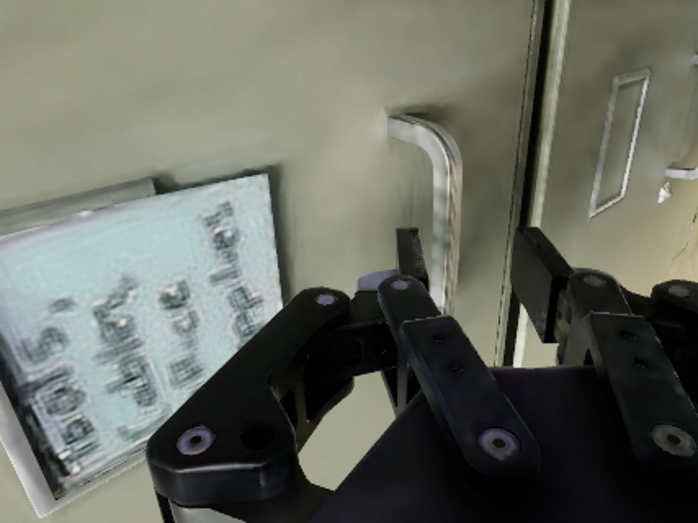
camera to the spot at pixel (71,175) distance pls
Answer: 0.124m
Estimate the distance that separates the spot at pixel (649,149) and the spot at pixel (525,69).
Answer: 0.183m
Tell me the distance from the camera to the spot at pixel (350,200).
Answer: 0.188m
